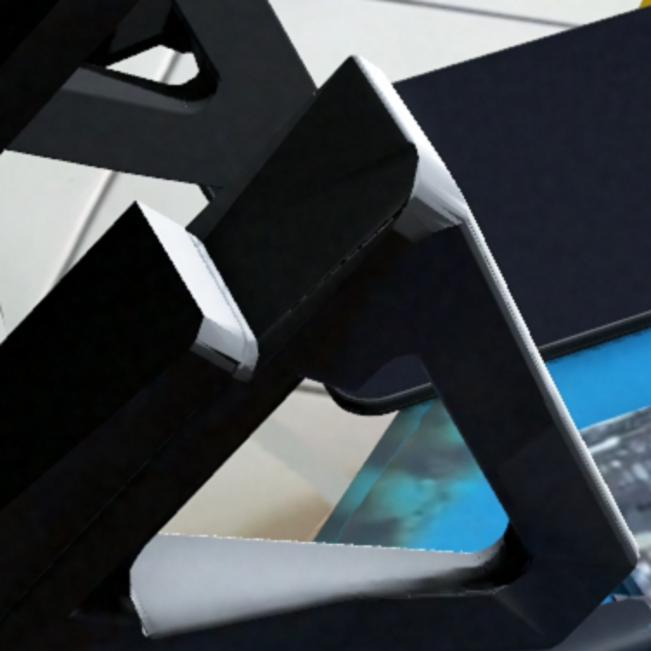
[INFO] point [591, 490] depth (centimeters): 34.4
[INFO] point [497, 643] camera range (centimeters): 35.4
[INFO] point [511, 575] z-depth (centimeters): 34.9
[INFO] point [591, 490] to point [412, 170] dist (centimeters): 6.2
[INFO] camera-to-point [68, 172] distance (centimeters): 173.2
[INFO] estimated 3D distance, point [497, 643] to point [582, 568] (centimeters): 1.2
